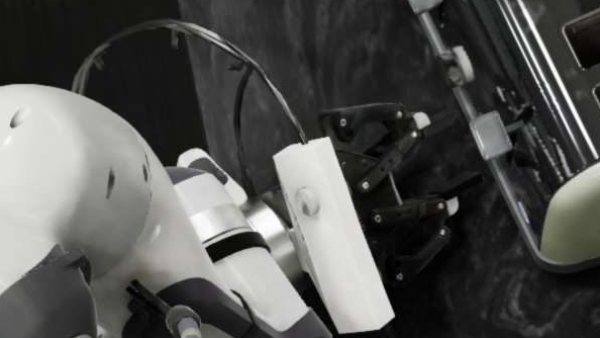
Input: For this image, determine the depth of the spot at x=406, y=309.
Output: 2.10m.
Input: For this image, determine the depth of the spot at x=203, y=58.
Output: 2.17m.
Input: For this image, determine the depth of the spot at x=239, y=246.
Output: 1.85m.
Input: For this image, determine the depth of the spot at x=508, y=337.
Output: 2.08m.
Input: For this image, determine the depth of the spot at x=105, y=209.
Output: 1.57m.
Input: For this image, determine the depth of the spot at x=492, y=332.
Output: 2.09m.
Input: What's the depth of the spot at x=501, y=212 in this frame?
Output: 2.12m.
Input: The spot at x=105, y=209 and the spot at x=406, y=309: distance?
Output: 0.57m.
